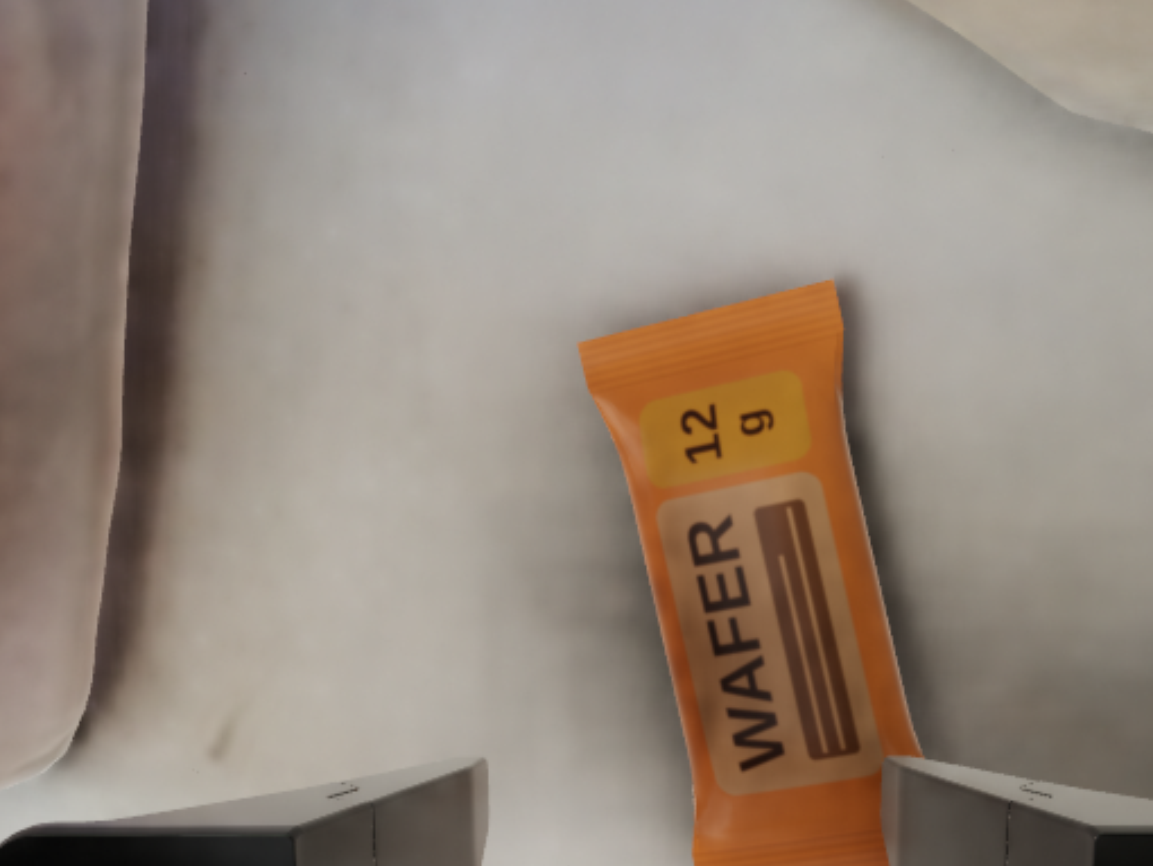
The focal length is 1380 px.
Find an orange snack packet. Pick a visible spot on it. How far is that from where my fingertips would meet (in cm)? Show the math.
Where the fingertips would meet: pixel (684, 782), depth ≈ 19.4 cm
Orange snack packet: pixel (790, 659), depth ≈ 21.3 cm
Forward = object depth - fingertip depth = 21.3 - 19.4 = 1.9 cm
Right of the fingertips ≈ 1.7 cm
Down from the fingertips ≈ -1.4 cm
Total distance = sqrt(forward^2 + right^2 + down^2) = sqrt(1.9^2 + 1.7^2 + (-1.4)^2) = 2.9 cm
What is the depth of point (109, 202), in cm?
23.7
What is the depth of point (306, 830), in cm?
12.3
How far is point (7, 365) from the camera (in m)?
0.225
